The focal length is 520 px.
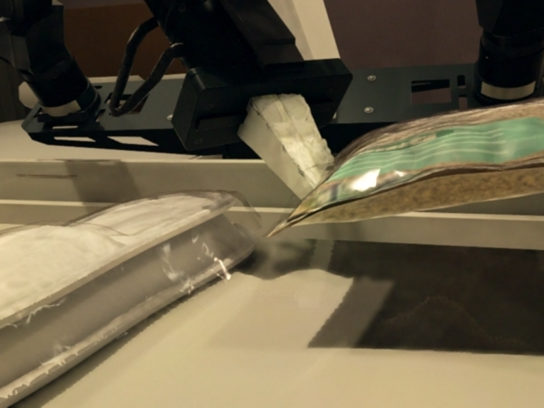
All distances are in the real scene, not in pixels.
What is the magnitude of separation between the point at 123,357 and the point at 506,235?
454 millimetres

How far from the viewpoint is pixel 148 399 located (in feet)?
0.647

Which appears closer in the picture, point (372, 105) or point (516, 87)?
point (516, 87)

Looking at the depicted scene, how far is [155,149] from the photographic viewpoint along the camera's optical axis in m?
0.826

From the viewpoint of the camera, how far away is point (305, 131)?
0.973 ft

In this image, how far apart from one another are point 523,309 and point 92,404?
0.192 meters

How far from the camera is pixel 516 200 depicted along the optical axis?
21.66 inches

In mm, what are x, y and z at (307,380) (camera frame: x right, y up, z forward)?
(14, -68, 200)

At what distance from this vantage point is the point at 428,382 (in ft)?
0.631

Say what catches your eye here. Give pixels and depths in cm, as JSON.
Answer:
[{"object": "white slipper", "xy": [15, 325], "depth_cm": 18.9}]

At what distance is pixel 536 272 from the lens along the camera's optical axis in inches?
10.90

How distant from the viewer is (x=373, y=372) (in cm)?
20.2

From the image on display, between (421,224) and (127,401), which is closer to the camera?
(127,401)

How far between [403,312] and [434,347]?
3.3 cm

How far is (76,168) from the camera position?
0.721 m

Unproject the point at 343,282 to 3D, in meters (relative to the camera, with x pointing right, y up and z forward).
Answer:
(0.039, -0.043, 0.283)

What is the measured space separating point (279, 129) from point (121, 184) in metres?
0.465

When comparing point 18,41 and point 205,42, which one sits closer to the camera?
point 205,42
